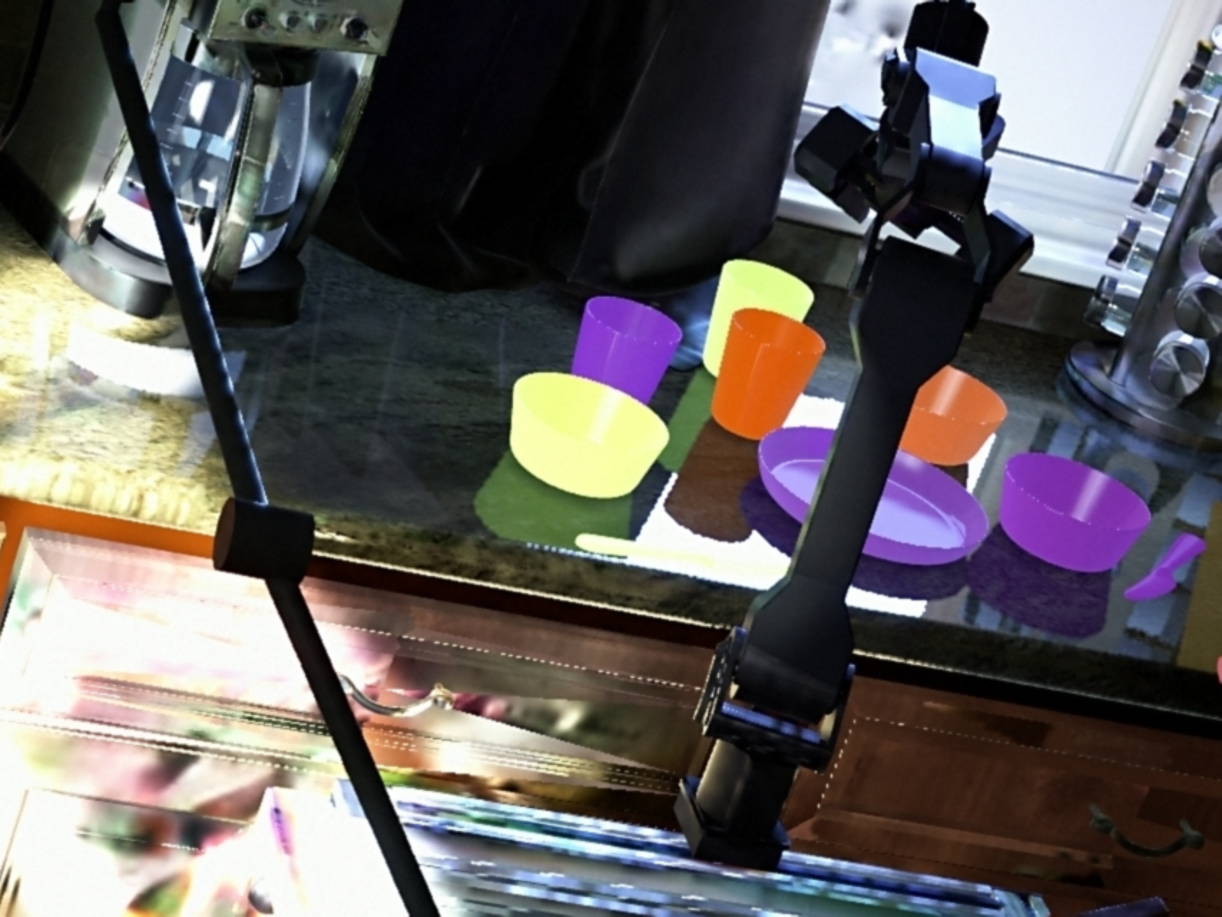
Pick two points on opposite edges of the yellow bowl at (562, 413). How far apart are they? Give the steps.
Physical size ≈ 10.9 cm
Opposite edges: (512, 413), (654, 460)
Size in the image = √((654 - 512)² + (460 - 413)²) = 150 px
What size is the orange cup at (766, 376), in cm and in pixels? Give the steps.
Physical size ≈ 10.4 cm
Opposite edges: (752, 438), (782, 315)
Size in the image = √((782 - 752)² + (438 - 315)²) = 127 px
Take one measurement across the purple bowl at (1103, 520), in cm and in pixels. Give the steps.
Physical size ≈ 10.8 cm
Opposite edges: (1003, 492), (1138, 537)
Size in the image = √((1138 - 1003)² + (537 - 492)²) = 142 px
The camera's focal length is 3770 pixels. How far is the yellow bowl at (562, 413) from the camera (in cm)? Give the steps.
Distance = focal length × physical size / size in the image = 3770 × 10.9 / 150 = 274.0 cm
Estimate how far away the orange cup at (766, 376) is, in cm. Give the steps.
Distance = focal length × physical size / size in the image = 3770 × 10.4 / 127 = 308.7 cm
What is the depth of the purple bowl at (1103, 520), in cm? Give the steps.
Distance = focal length × physical size / size in the image = 3770 × 10.8 / 142 = 286.7 cm
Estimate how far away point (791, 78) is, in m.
3.066
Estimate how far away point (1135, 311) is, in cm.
323.5
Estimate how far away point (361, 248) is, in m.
3.016
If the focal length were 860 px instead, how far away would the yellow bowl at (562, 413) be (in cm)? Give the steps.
Distance = focal length × physical size / size in the image = 860 × 10.9 / 150 = 62.5 cm
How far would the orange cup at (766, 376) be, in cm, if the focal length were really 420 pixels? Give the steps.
Distance = focal length × physical size / size in the image = 420 × 10.4 / 127 = 34.4 cm
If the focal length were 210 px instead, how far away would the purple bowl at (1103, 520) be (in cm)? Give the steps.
Distance = focal length × physical size / size in the image = 210 × 10.8 / 142 = 16.0 cm
